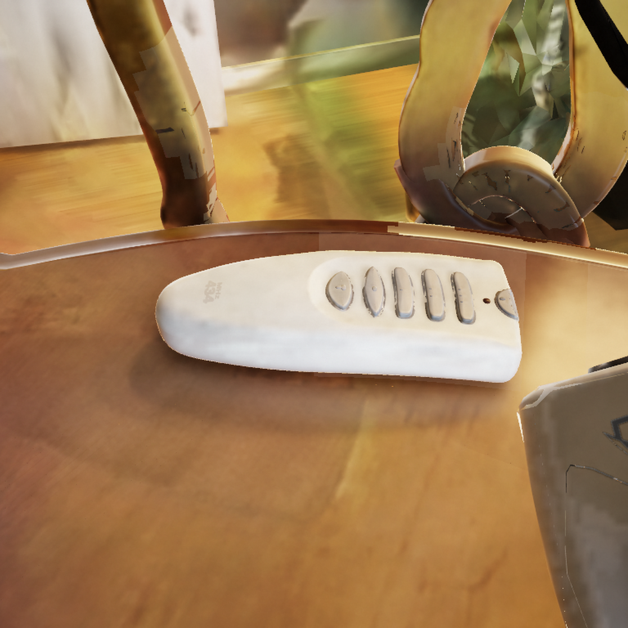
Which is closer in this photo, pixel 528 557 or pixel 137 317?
pixel 528 557

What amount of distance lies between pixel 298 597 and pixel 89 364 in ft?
0.389

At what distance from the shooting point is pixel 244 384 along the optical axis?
265 mm

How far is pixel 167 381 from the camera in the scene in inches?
10.49

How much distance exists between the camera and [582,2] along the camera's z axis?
0.134 m

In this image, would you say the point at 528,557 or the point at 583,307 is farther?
the point at 583,307

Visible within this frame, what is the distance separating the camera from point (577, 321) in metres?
0.283

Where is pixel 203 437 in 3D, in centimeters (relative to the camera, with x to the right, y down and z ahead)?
(-3.8, 4.2, 25.0)

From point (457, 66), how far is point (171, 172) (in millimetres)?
174

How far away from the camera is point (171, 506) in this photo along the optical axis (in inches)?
9.13

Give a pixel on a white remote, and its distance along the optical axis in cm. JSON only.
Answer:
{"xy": [326, 289], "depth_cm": 26.2}

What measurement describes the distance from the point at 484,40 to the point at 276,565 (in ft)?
0.985

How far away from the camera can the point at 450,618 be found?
206 mm

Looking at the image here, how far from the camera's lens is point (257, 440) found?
0.815 ft

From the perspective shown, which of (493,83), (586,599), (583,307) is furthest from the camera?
(493,83)

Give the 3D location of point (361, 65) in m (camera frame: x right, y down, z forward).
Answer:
(0.121, -0.637, 1.873)

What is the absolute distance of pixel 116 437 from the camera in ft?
0.821

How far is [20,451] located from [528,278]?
0.670ft
